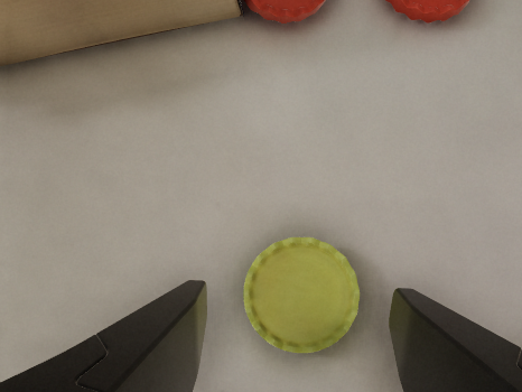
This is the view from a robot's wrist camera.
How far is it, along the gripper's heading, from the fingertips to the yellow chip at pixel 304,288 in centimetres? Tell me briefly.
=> Roughly 1.7 centimeters.
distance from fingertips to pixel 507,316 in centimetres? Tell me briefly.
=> approx 6.6 centimeters
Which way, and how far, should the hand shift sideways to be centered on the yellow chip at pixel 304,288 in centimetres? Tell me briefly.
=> It comes to 0.2 centimeters to the right.
